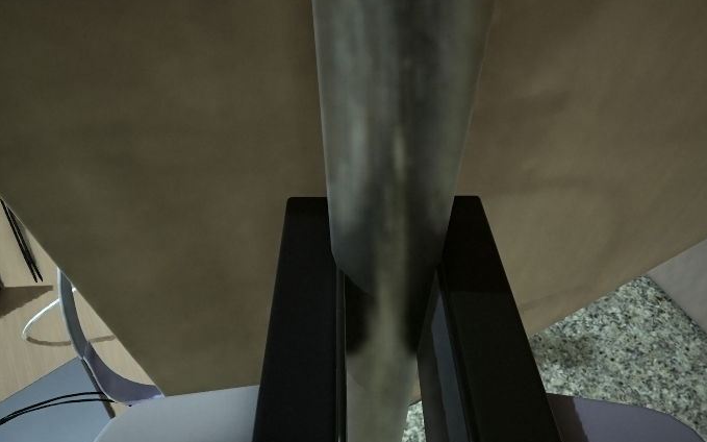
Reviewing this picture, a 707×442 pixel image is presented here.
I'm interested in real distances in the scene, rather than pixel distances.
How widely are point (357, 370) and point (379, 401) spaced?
11 mm

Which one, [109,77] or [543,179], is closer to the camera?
[109,77]

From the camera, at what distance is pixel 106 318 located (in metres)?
0.097

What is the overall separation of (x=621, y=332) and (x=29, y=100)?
964mm

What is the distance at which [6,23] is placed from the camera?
56mm

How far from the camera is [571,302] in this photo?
25.0 centimetres

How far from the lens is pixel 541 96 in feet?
0.373

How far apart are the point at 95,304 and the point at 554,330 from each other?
891mm

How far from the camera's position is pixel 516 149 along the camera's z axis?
4.91 inches

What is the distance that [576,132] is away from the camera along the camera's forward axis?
133 millimetres

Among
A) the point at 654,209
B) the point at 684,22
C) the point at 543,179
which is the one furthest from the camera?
the point at 654,209

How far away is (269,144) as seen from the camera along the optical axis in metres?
0.086

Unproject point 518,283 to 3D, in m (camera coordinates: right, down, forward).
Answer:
(0.055, 0.021, 0.193)

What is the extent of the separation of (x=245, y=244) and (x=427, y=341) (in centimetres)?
4.6

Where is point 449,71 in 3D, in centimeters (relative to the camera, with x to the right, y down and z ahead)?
(0.6, -0.9, 3.6)

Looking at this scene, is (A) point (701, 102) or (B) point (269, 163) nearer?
(B) point (269, 163)

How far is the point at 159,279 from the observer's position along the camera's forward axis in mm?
97
